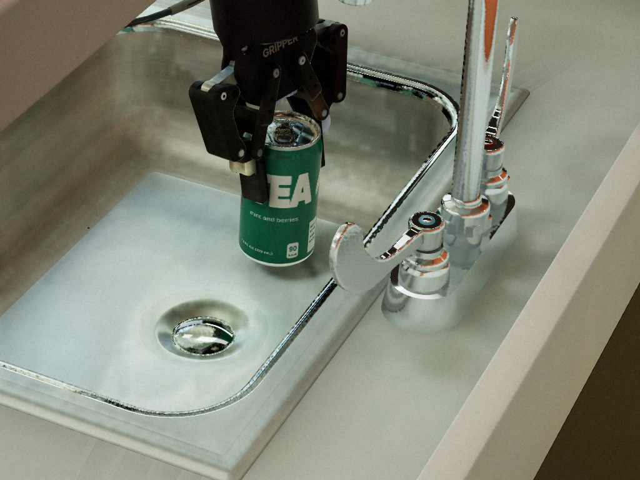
### Quick check: how far is the green can at column 289, row 168 from the faucet spout at column 470, row 117 (m)? A rough figure will do. Number only.
0.2

### Compared with the surface at column 46, row 219, is the faucet spout at column 470, row 117 closer to the camera? (yes/no)
Yes.

### How far is the surface at column 44, row 285 from where the picture was taken (m)? A rough figure will do. Number only.
1.3

### depth of the green can at column 289, row 168
(in m) A rough figure will do. Number only.
1.2

### Which has more distance from the camera: the surface at column 341, row 333 or the surface at column 267, row 185?
surface at column 267, row 185

### Depth reading at the surface at column 314, row 237 (m)? A rough figure will do. Number only.
1.3

### Give the depth of the surface at column 329, row 141 relative to the camera. (in m) A rough figure will do. Number only.
1.4

### depth from camera for the surface at column 182, row 235
(in m) A rough figure will do. Number only.
1.3

